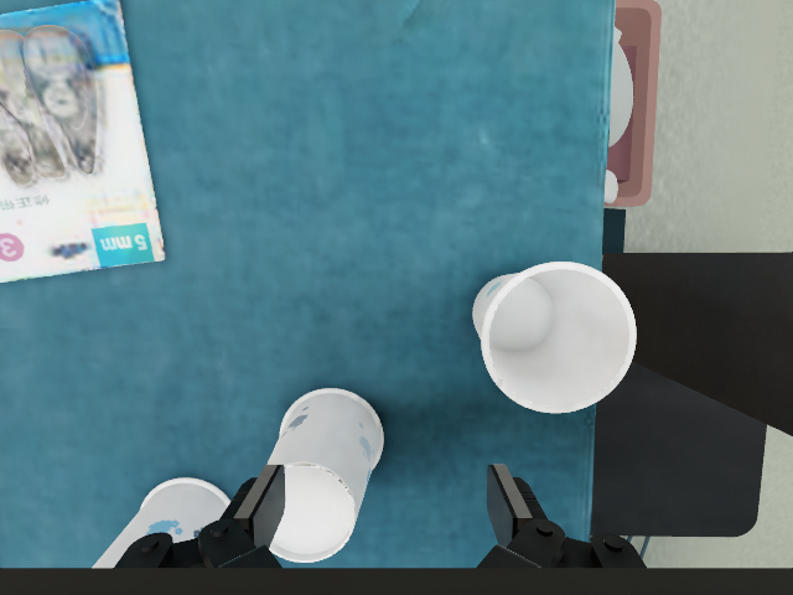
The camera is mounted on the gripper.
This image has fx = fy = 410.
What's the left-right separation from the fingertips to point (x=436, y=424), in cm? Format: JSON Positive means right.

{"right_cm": 3.3}

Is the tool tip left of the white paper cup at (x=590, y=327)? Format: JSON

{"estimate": true}

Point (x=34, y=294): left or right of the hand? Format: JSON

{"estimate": "left"}

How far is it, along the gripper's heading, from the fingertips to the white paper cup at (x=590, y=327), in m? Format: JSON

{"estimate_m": 0.057}

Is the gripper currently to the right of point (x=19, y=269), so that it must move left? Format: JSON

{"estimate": true}

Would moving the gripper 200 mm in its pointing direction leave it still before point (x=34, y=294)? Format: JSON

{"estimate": false}

